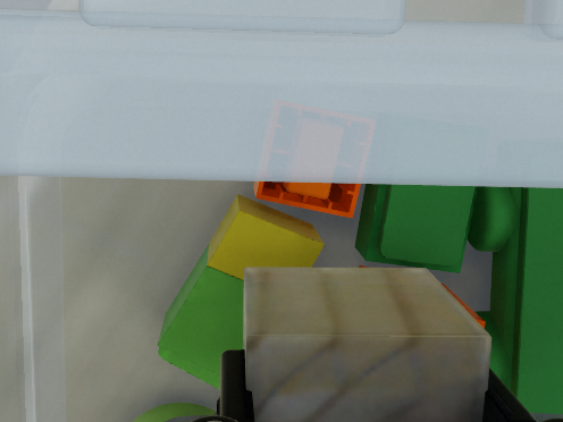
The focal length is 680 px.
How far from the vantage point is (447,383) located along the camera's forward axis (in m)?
0.14

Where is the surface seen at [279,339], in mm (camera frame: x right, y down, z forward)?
(0, 26, 136)

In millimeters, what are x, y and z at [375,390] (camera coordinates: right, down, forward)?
(19, 37, 140)

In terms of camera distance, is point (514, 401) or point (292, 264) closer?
point (514, 401)

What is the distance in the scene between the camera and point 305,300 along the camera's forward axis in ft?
0.52

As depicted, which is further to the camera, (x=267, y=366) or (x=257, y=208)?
(x=257, y=208)

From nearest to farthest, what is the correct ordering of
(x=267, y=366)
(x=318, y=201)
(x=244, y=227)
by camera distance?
1. (x=267, y=366)
2. (x=244, y=227)
3. (x=318, y=201)

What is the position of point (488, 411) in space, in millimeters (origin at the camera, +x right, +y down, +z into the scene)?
(41, 40, 140)

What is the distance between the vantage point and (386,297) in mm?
160

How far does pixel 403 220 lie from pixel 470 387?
0.08 meters

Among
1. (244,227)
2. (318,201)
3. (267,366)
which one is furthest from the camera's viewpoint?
(318,201)

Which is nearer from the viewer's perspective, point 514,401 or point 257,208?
point 514,401

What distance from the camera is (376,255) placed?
0.734 feet

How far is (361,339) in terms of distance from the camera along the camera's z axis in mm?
137

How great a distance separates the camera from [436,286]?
0.17 m

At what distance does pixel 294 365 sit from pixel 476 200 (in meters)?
0.11

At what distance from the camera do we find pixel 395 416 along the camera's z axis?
141 millimetres

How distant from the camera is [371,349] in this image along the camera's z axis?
0.453 feet

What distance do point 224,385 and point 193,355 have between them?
0.07 meters

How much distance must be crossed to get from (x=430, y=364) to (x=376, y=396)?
1.3 cm

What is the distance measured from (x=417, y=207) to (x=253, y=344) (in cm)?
9.8

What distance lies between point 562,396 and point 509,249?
50 millimetres

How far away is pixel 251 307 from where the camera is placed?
151mm
